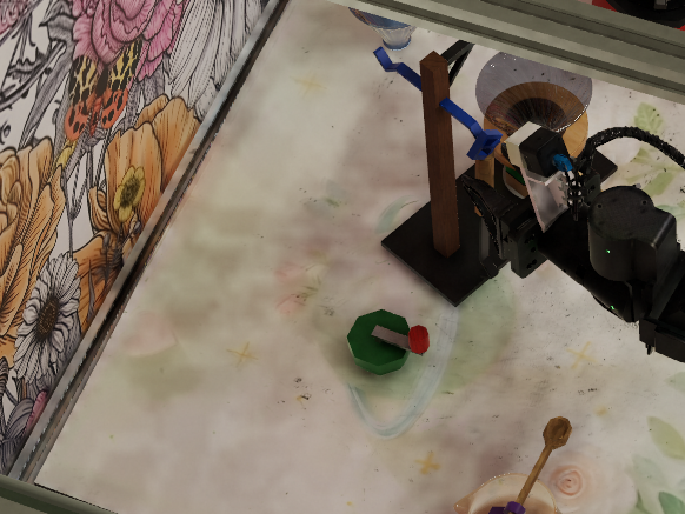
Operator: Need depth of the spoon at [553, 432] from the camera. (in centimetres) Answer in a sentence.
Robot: Seen from the camera, the spoon at [553, 432] lies at a depth of 252 cm.
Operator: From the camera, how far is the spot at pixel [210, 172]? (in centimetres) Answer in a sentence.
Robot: From the viewpoint of this photo, the spot at pixel [210, 172] is 282 cm away.
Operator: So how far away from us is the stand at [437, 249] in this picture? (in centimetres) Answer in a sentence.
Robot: In camera coordinates, the stand at [437, 249] has a depth of 274 cm.
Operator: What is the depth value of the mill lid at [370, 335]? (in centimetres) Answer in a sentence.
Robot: Relative to the camera, the mill lid at [370, 335] sits at a depth of 266 cm.
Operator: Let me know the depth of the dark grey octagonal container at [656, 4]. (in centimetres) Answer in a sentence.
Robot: From the viewpoint of this photo, the dark grey octagonal container at [656, 4] is 274 cm away.
